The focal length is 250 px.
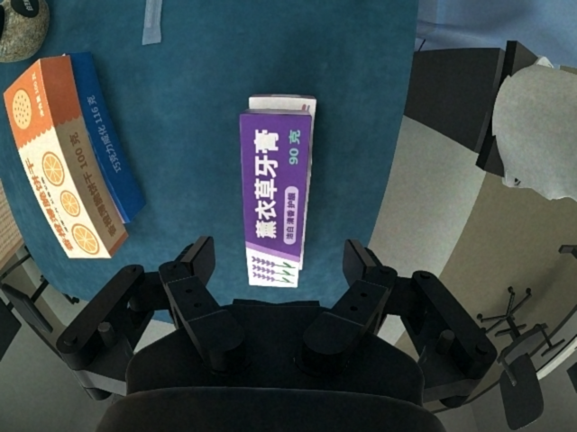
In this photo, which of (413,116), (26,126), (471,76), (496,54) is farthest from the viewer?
(413,116)

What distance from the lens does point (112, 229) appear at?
0.781ft

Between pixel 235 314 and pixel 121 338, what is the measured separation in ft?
0.14

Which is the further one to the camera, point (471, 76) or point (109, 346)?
point (471, 76)

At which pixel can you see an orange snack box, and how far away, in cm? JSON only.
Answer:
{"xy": [75, 216], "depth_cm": 20.3}

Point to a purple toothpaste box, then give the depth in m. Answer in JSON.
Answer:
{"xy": [270, 256], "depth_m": 0.252}

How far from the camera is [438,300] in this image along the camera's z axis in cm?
8.1

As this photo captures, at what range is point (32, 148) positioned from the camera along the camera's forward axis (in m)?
0.16

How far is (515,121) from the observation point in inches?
7.06

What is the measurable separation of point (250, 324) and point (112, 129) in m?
0.29

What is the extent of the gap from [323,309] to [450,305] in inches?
1.92

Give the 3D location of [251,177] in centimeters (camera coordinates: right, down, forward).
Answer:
(-3.0, -3.2, 20.7)

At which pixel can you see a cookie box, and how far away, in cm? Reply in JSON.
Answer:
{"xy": [114, 157], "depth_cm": 23.9}

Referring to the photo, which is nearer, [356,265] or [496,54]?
[356,265]

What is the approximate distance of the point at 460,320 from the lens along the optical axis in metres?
0.07

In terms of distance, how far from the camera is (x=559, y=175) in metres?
0.14

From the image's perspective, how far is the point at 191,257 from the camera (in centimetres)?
11.4

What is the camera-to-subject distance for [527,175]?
0.633 feet

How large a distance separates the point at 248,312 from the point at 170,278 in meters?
0.04

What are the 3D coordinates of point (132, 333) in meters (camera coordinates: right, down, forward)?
(-0.062, 0.047, 0.080)
